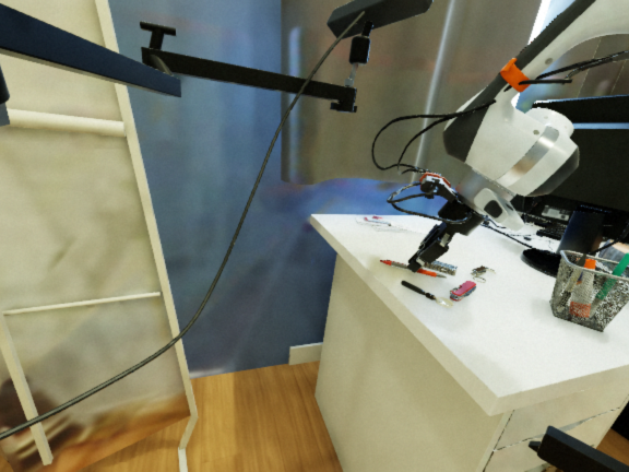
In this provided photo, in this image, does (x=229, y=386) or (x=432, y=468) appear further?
(x=229, y=386)

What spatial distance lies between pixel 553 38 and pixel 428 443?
0.66m

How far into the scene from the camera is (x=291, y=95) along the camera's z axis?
0.72 meters

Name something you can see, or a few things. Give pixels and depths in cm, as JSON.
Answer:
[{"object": "metal mesh basket", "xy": [591, 322], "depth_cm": 53.1}]

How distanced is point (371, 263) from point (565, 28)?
1.550 feet

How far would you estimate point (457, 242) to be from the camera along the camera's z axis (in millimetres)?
891

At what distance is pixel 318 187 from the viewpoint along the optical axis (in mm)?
1015

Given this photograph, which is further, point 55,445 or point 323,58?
point 55,445

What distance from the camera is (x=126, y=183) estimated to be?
57.4cm

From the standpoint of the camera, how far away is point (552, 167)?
1.299 ft

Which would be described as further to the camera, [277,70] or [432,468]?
[277,70]

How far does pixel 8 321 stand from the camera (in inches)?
22.60

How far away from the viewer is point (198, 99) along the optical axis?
79.5 cm

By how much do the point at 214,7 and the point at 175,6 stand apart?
9.7 centimetres

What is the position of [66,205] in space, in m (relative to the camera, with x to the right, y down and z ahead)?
(-0.495, -0.059, 0.545)

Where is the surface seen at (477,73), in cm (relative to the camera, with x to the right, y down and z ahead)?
(52.6, -52.5, 93.2)

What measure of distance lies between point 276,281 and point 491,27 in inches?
43.05

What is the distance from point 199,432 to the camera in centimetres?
94.7
